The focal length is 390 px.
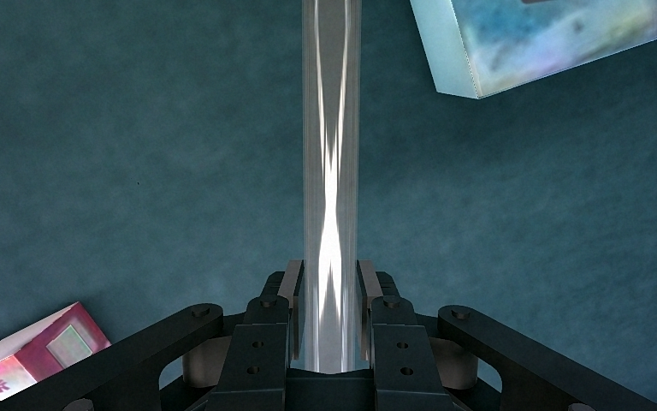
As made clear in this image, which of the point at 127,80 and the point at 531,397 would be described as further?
the point at 127,80

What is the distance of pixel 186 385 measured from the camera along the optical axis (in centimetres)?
10.8

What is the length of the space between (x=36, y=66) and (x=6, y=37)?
0.068 ft

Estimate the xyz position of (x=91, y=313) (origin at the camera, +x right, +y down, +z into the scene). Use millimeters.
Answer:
(-172, 78, 285)

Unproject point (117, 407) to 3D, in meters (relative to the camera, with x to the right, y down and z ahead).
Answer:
(-0.044, 0.042, 0.082)

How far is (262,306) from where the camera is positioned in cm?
11.2

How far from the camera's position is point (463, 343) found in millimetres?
100

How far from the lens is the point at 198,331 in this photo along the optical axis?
3.96 inches

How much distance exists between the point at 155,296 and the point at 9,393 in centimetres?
9.3

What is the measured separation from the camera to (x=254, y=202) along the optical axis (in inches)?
10.12

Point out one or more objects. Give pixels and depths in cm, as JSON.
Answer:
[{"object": "empty glass test tube", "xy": [328, 241], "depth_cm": 13.7}]

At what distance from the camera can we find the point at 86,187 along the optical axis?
0.837ft

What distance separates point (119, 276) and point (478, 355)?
25.7 cm

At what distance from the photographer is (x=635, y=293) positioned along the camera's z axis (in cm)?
27.5

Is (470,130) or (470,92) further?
(470,130)

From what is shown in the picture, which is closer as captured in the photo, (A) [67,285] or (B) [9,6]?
(B) [9,6]

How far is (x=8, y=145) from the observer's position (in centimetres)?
24.7
